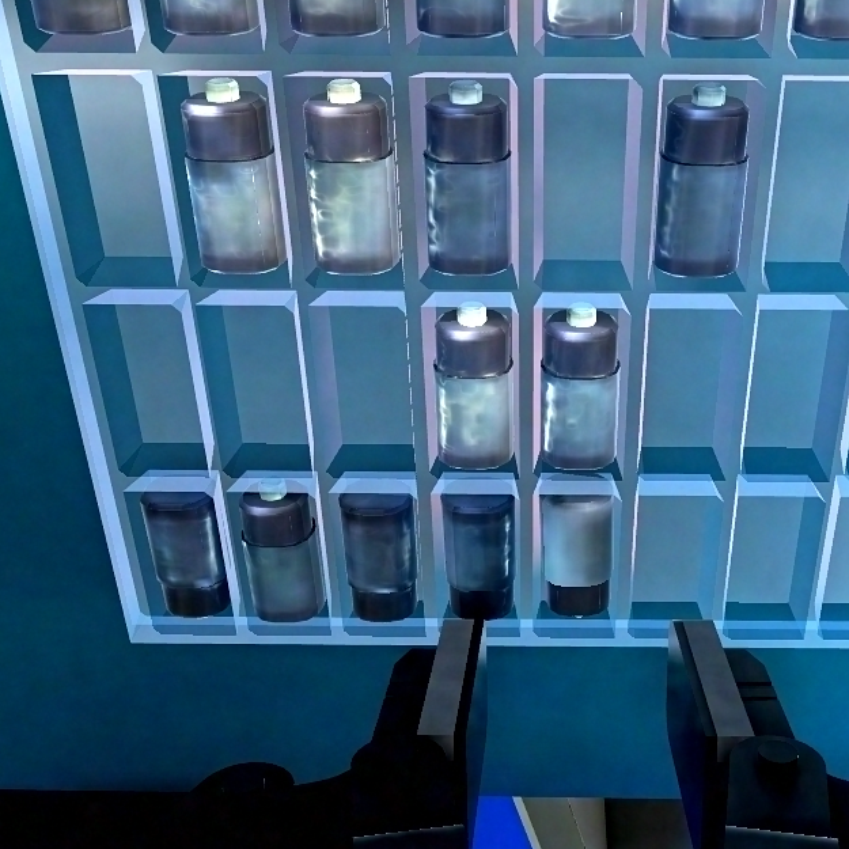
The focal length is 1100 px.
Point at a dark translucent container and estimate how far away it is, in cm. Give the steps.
Location: (366, 535)
Opposite edges: (345, 559), (416, 554)
Size in the image = √((416 - 345)² + (559 - 554)²) = 71 px
Real size ≈ 1.2 cm
Depth = focal length · real size / size in the image = 1100 · 1.2 / 71 = 18.6 cm
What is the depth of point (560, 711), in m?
0.22
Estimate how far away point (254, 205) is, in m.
0.15
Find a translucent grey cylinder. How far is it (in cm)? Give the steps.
Location: (250, 242)
Opposite edges: (220, 77), (243, 274)
Size in the image = √((243 - 220)² + (274 - 77)²) = 198 px
Real size ≈ 2.7 cm
Depth = focal length · real size / size in the image = 1100 · 2.7 / 198 = 15.0 cm
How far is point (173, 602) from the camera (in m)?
0.19
